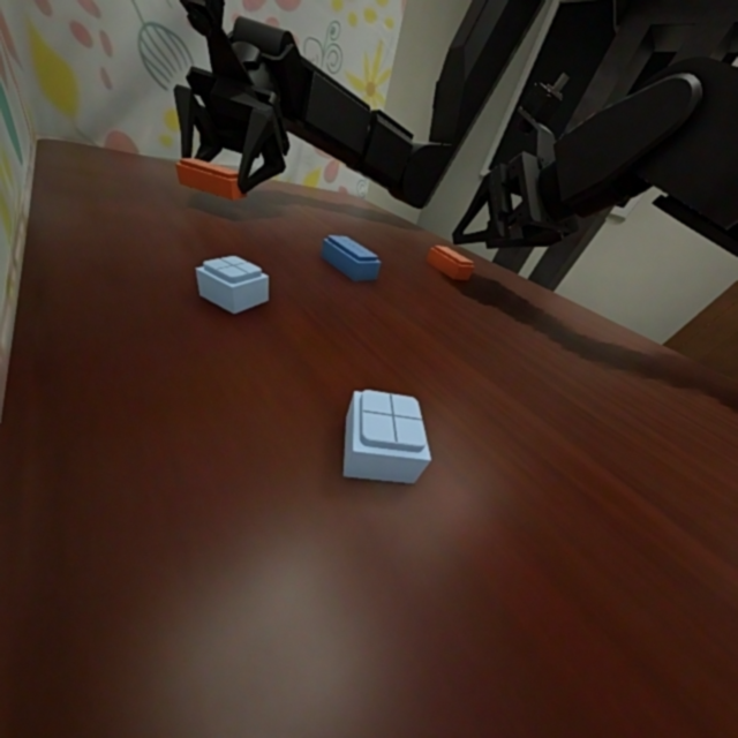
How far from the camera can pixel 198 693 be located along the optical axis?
0.200ft

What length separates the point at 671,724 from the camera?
7.7 centimetres

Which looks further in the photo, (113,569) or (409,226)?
(409,226)

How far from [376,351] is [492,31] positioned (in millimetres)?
574

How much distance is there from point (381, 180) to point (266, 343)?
0.470 metres

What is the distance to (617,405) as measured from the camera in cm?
21.2

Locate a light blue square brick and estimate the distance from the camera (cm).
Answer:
[238, 277], 16.7 cm

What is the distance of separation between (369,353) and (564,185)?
0.235 meters

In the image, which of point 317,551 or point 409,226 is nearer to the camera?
point 317,551

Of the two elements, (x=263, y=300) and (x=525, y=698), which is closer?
(x=525, y=698)

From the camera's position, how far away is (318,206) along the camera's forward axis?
0.504 meters

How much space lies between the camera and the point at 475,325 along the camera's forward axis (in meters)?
0.262

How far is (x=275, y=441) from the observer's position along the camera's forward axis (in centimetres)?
11.4

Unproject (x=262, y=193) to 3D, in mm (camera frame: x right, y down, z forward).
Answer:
(-192, -316, 472)

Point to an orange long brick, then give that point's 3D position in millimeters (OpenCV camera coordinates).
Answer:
[225, 179], at (-158, -209, 289)

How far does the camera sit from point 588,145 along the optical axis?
0.704ft

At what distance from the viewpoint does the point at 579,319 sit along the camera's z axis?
0.367 m

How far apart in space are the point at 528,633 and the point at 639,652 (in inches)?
1.61

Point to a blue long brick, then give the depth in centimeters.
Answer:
(351, 263), 26.6 centimeters

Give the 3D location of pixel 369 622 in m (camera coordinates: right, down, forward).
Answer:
(0.000, 0.075, 0.077)
